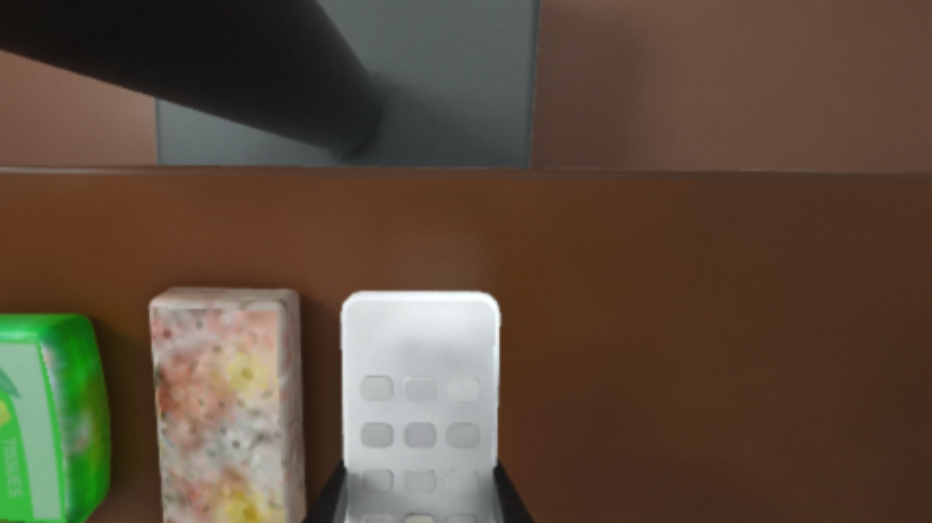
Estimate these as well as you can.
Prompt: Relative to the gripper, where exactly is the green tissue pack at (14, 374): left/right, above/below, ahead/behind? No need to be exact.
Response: 0.15m to the left, then 0.00m up, then 0.03m forward

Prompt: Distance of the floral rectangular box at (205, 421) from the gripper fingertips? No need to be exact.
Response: 0.09m

